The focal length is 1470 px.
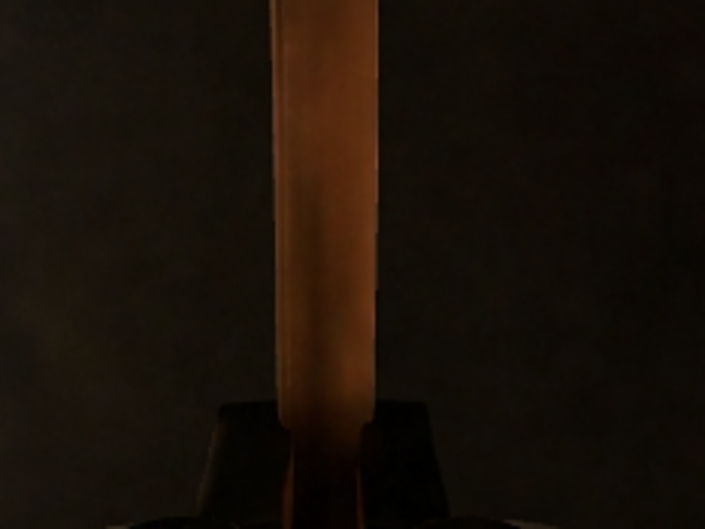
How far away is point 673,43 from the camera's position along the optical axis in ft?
1.158

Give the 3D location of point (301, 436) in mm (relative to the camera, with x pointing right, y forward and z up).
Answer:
(-5, 146, -17)

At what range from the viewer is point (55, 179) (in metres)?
0.354

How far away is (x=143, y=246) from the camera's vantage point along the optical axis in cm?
35.5

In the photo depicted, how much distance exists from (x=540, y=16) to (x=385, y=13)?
37 millimetres

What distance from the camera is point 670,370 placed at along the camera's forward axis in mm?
360

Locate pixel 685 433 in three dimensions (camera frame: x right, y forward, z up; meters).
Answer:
(0.080, 0.361, -0.041)

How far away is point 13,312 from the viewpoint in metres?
0.356

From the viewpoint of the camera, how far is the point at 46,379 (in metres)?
0.358

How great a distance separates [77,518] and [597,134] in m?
0.157

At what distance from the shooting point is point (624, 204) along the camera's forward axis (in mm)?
356

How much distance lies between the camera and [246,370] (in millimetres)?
358

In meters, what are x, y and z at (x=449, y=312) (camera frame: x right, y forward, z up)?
(0.023, 0.358, -0.011)

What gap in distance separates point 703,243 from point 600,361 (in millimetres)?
38

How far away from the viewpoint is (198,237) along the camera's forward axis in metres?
0.355
